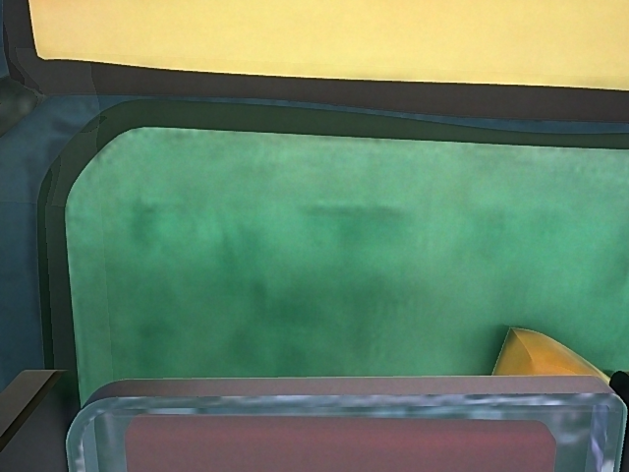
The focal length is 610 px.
Is the gap between the camera and the point at x=25, y=432 smaller than 99 millimetres?
Yes.
What's the distance to the point at x=298, y=314 from the camera position? (Unit: millimeters) Say it as you would aloud.
Two hundred fifteen millimetres.
Guess how far the point at x=330, y=333 is from the lens. (Unit: millimeters) Say it as you would aloud.
Two hundred seventeen millimetres.
Tell me how far into the scene the point at x=483, y=235 sits, measured from the camera. (Unit: millimeters) Say it as you would aloud.
Two hundred seven millimetres.
How much distance lies between the point at x=330, y=333 and the point at x=421, y=30, point to point? (Unit: millimeters) Say it as you would aloud.
One hundred six millimetres.
Is the point at x=421, y=30 farther from the camera than the point at x=159, y=353?
No.
Depth to the point at x=421, y=37, please. (Unit: millimeters) Say it as you would aloud.
One hundred eighty-nine millimetres.
How long would a straight line from the point at x=298, y=314 to the point at x=159, y=353 be? (Unit: millimeters) Say it as you would aloud.
Fifty-three millimetres.
